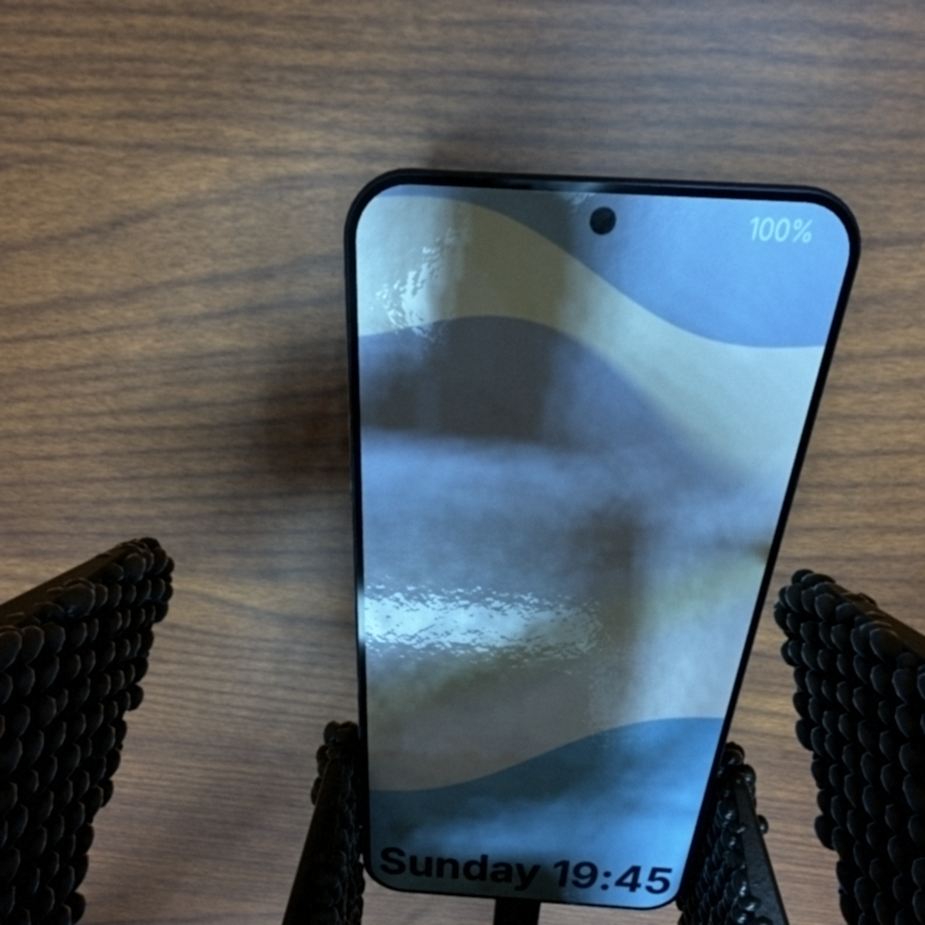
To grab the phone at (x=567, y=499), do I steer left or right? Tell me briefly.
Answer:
The phone at (x=567, y=499) is positioned to the gripper's right.
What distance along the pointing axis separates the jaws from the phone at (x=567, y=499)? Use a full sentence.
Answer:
The axial distance from the jaws to the phone at (x=567, y=499) is 0.015 metres.
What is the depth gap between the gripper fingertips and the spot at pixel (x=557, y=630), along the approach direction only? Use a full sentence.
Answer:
Looking down the gripper's axis, the fingertips are behind the spot at pixel (x=557, y=630) by 0.010 metres.
